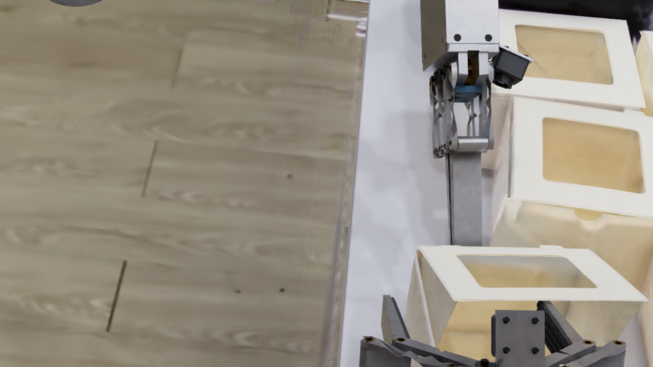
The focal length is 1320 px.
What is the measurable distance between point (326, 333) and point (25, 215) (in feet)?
1.891

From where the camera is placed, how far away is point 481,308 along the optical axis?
1.007m

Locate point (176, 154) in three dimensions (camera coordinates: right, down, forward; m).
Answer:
(-0.280, -0.055, 2.464)

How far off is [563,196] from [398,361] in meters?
0.308

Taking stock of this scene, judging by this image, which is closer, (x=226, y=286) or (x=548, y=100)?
(x=548, y=100)

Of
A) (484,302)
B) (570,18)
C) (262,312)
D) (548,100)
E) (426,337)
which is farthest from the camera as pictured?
(262,312)

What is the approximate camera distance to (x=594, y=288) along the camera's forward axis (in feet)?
2.863

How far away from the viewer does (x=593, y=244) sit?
1032mm

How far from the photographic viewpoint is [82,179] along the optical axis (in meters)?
2.388

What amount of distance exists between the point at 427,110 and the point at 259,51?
1533 millimetres

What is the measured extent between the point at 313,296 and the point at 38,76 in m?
0.778

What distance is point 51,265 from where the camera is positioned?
2.220 metres

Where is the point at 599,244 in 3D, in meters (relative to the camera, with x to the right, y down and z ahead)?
(0.213, 0.048, 1.031)

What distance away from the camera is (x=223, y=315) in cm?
216.9

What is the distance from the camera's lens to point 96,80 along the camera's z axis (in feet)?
8.564

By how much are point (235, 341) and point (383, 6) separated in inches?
35.94

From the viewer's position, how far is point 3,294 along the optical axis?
2160 millimetres

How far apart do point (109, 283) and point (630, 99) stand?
4.160 ft

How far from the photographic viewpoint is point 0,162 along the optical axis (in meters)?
2.403

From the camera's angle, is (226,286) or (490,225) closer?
(490,225)

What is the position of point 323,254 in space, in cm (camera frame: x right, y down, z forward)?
(-0.5, 12.3, 229.9)

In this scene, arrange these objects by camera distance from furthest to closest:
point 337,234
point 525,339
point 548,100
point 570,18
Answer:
point 337,234 > point 570,18 > point 548,100 > point 525,339

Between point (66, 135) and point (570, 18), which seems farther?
point (66, 135)
